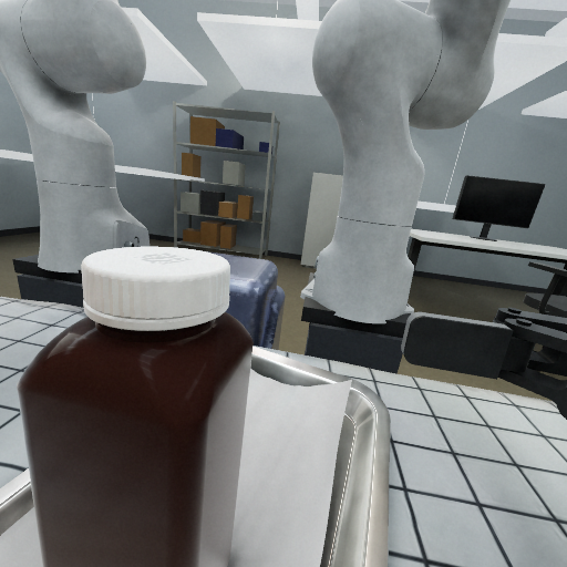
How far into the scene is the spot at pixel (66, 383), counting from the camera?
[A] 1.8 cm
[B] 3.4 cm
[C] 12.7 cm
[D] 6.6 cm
D
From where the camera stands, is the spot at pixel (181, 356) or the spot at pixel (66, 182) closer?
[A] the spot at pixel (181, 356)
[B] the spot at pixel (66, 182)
A
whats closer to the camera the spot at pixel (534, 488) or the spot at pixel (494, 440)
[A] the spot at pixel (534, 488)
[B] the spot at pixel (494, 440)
A
